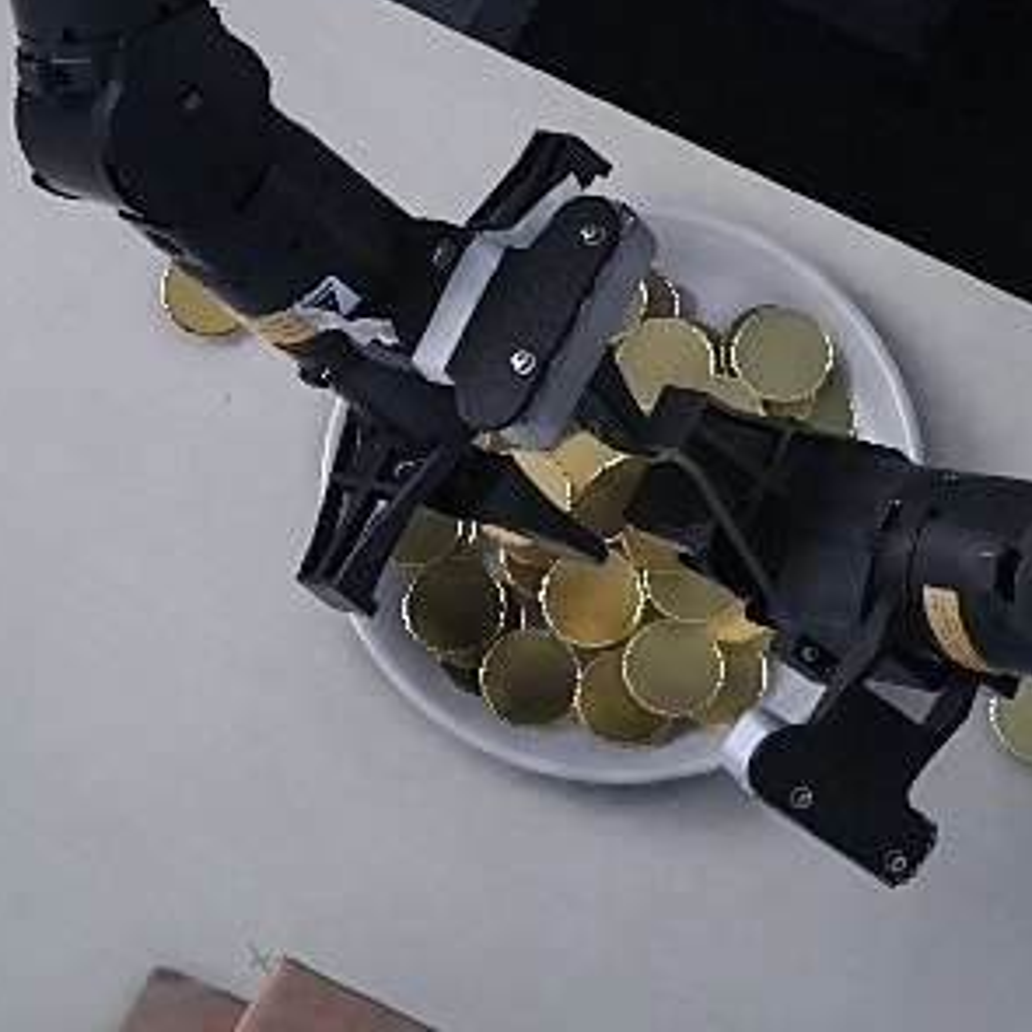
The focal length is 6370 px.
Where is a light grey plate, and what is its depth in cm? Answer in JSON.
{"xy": [718, 285], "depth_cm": 215.3}
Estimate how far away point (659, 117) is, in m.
2.446
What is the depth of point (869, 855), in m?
1.900
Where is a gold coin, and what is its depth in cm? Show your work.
Location: (446, 610)
Opposite edges: (405, 605), (507, 605)
Size in pixels = 507 - 405 = 102 px
Real size ≈ 3.4 cm
Depth = focal length * real size / size in pixels = 6370 * 3.4 / 102 = 212.3 cm
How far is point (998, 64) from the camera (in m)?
2.450
